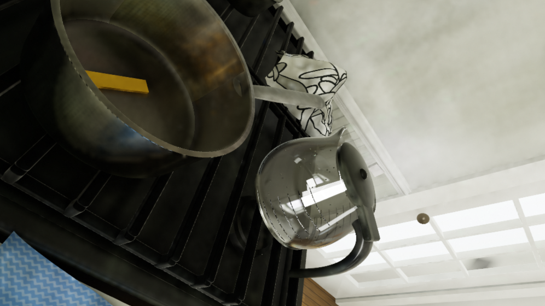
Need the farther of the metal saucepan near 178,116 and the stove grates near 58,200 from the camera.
It's the metal saucepan.
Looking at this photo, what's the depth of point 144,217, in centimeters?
Close to 27.8 cm.
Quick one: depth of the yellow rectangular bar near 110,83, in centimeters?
Roughly 28.8 cm from the viewpoint.
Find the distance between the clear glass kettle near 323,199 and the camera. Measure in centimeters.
That's 35.3 cm.
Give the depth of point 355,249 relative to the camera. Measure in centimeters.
36.0 cm from the camera.
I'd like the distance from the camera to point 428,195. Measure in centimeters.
The depth is 126.3 cm.
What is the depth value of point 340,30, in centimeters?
That's 88.0 cm.
